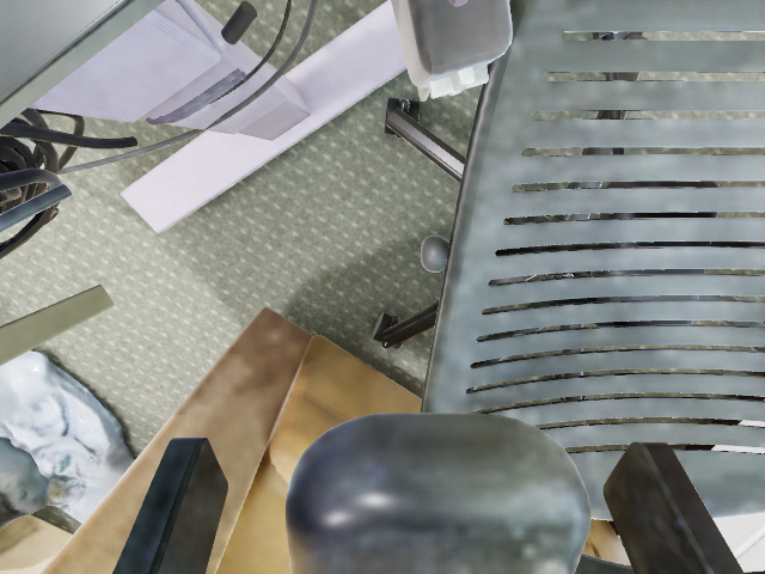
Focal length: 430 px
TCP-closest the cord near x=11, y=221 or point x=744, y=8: the cord near x=11, y=221
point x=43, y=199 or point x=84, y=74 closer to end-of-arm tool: point x=43, y=199
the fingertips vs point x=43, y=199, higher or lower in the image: lower
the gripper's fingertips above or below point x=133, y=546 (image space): above
